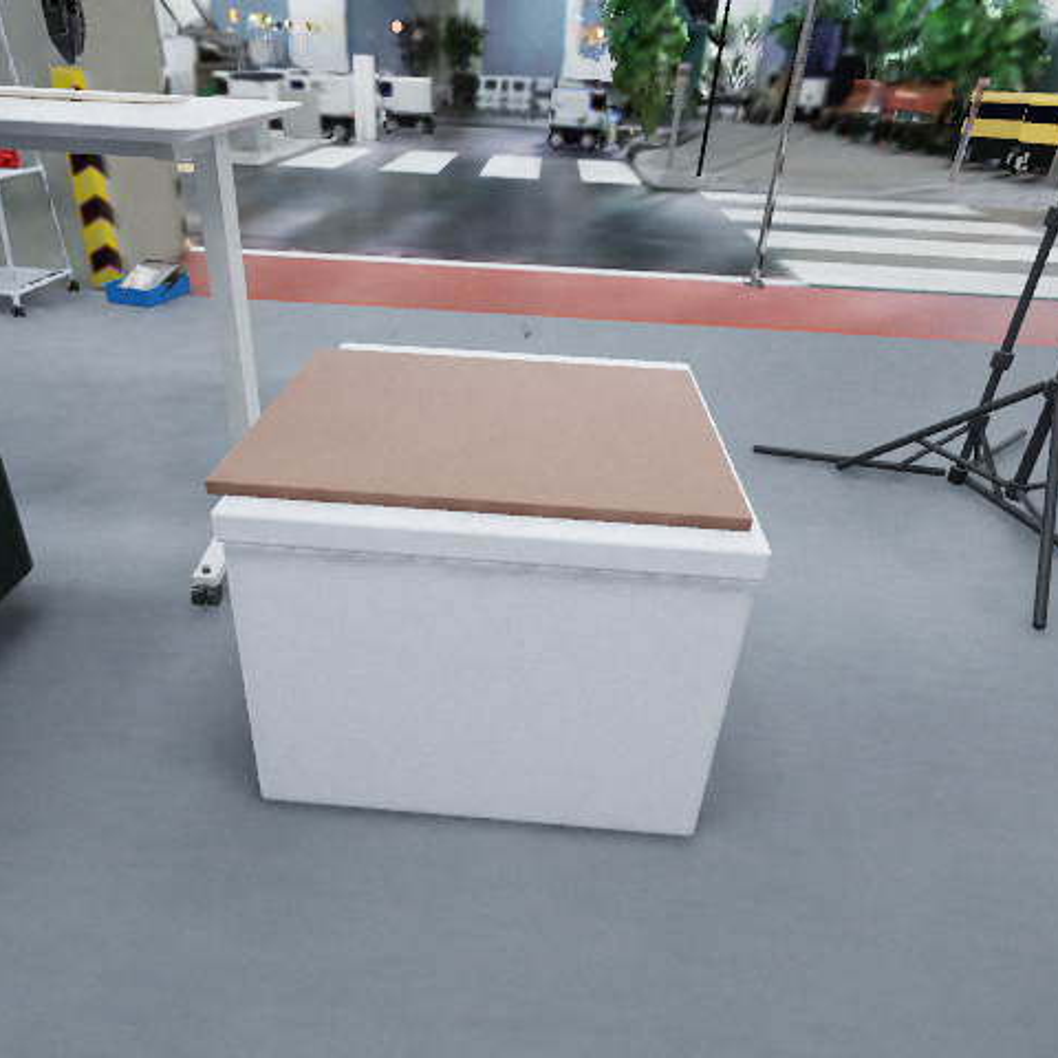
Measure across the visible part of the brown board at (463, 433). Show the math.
Physical size ≈ 58.1 cm
Opposite edges: (258, 419), (722, 451)
Apparent size = √((722 - 258)² + (451 - 419)²) = 465 px
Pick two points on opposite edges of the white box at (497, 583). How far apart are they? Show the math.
Physical size ≈ 57.1 cm
Opposite edges: (225, 560), (751, 605)
Apparent size = √((751 - 225)² + (605 - 560)²) = 528 px
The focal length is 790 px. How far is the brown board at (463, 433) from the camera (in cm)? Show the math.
Depth = focal length × physical size / apparent size = 790 × 58.1 / 465 = 98.7 cm
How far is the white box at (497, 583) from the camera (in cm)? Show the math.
Depth = focal length × physical size / apparent size = 790 × 57.1 / 528 = 85.4 cm
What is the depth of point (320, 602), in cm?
88.1
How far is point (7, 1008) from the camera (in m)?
0.819
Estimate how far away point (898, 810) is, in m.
1.088
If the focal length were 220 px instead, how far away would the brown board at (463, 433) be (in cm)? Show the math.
Depth = focal length × physical size / apparent size = 220 × 58.1 / 465 = 27.5 cm
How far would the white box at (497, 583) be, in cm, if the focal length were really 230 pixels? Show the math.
Depth = focal length × physical size / apparent size = 230 × 57.1 / 528 = 24.9 cm
